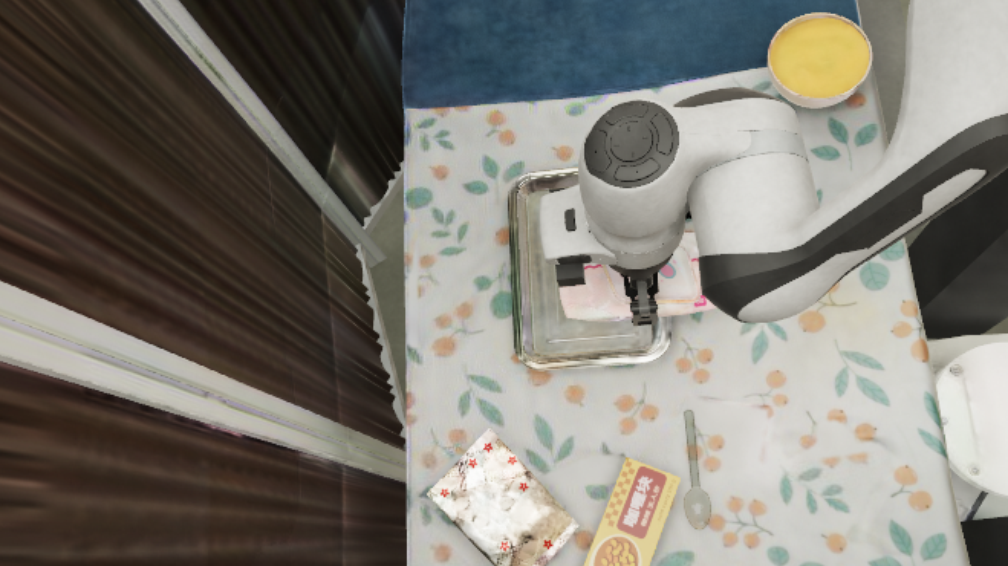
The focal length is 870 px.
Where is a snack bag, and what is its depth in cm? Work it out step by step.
Position in the image: (523, 523)
Edges: (457, 460), (550, 559)
Apparent size = √((550 - 457)² + (559 - 460)²) = 136 px
Actual size ≈ 15.0 cm
Depth = focal length · actual size / apparent size = 870 · 15.0 / 136 = 96.0 cm
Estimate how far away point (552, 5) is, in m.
1.17
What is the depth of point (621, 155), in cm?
63.5
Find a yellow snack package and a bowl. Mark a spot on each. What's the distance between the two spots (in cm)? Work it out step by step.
Yellow snack package: at (632, 551), depth ≈ 93.6 cm
Bowl: at (808, 54), depth ≈ 103.7 cm
Offset across the image ≈ 60.8 cm
Depth offset = 103.7 - 93.6 = 10.1 cm
Distance = √(offset across the image² + depth offset²) = √(60.8² + 10.1²) = 61.6 cm
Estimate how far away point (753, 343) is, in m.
1.00
